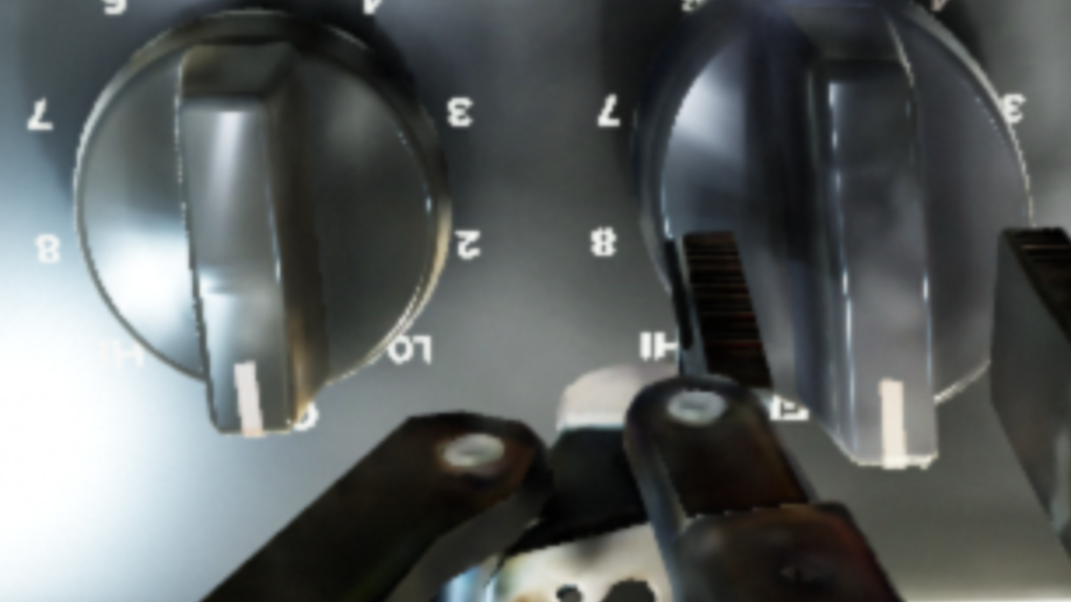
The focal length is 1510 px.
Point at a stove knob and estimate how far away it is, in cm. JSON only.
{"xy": [309, 204], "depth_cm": 18.4}
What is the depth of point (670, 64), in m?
0.19
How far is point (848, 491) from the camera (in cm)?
21.4
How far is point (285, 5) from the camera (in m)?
0.19
